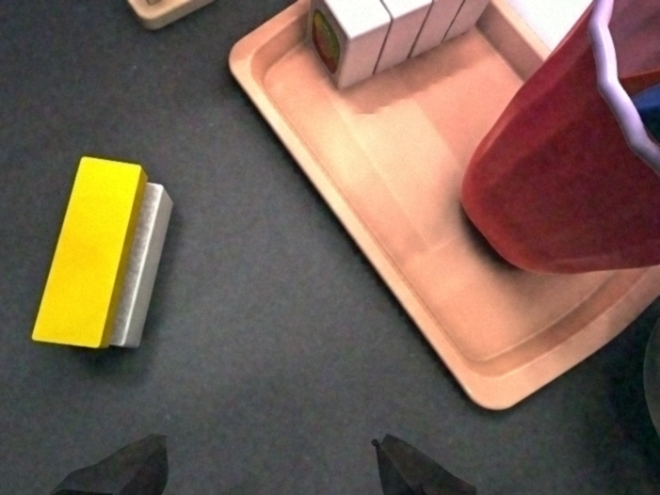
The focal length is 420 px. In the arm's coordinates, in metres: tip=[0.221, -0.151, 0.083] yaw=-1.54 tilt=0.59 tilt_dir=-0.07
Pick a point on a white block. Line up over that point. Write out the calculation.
White block: at (394, 45)
Where the gripper would land: (269, 415)
Gap right in the image: about 0.057 m
Gap up in the image: about 0.174 m
Image right, in the arm's axes = (cos(yaw), sin(yaw)) = (cos(-1.54), sin(-1.54)) = (0.031, -1.000)
Image up, in the arm's axes = (-sin(yaw), cos(yaw)) = (1.000, 0.031)
Move = gap right * image right + gap up * image up = 0.057 * (0.031, -1.000) + 0.174 * (1.000, 0.031) = (0.176, -0.052) m
New position = tip + move = (0.221, -0.151) + (0.176, -0.052) = (0.397, -0.203) m
Length of the move = sqrt(0.176^2 + (-0.052)^2) = 0.184 m
Lined up already (within 0.02 m)? 0.184 >= 0.02, so no
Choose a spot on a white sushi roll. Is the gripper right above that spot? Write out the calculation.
White sushi roll: at (472, 7)
Where the gripper would land: (269, 415)
Gap right in the image: about 0.097 m
Gap up in the image: about 0.196 m
Image right, in the arm's axes = (cos(yaw), sin(yaw)) = (cos(-1.54), sin(-1.54)) = (0.031, -1.000)
Image up, in the arm's axes = (-sin(yaw), cos(yaw)) = (1.000, 0.031)
Move = gap right * image right + gap up * image up = 0.097 * (0.031, -1.000) + 0.196 * (1.000, 0.031) = (0.199, -0.091) m
New position = tip + move = (0.221, -0.151) + (0.199, -0.091) = (0.420, -0.242) m
Length of the move = sqrt(0.199^2 + (-0.091)^2) = 0.219 m
Lined up (within 0.02 m)? 0.219 >= 0.02, so no
